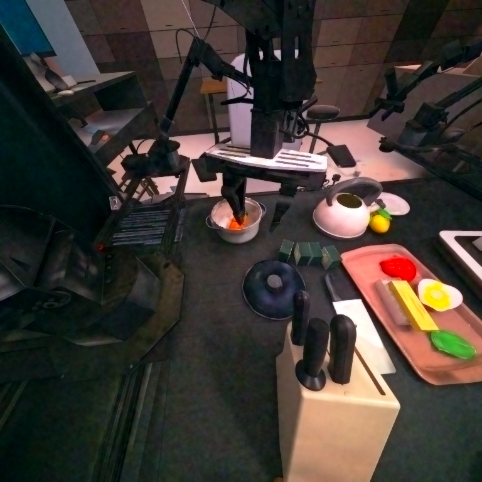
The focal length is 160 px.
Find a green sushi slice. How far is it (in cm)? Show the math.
Position in the image: (301, 253)
Edges: (302, 242), (302, 265)
Size in pixels = 265 - 242 = 23 px
Physical size: about 4.9 cm
Depth = focal length * physical size / size in pixels = 160 * 4.9 / 23 = 34.1 cm
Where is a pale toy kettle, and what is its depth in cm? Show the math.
Position in the image: (341, 224)
Edges: (328, 189), (368, 222)
Size in pixels = sqrt((368 - 328)^2 + (222 - 189)^2) = 52 px
Physical size: about 11.5 cm
Depth = focal length * physical size / size in pixels = 160 * 11.5 / 52 = 35.4 cm
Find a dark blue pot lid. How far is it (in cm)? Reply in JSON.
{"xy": [271, 302], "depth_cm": 28.8}
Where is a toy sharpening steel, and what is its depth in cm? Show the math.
Position in the image: (304, 373)
Edges: (309, 389), (314, 317)
Size in pixels = sqrt((314 - 309)^2 + (389 - 317)^2) = 72 px
Physical size: about 5.5 cm
Depth = focal length * physical size / size in pixels = 160 * 5.5 / 72 = 12.2 cm
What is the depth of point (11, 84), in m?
0.29
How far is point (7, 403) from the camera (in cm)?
21.9
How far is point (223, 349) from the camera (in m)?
0.26
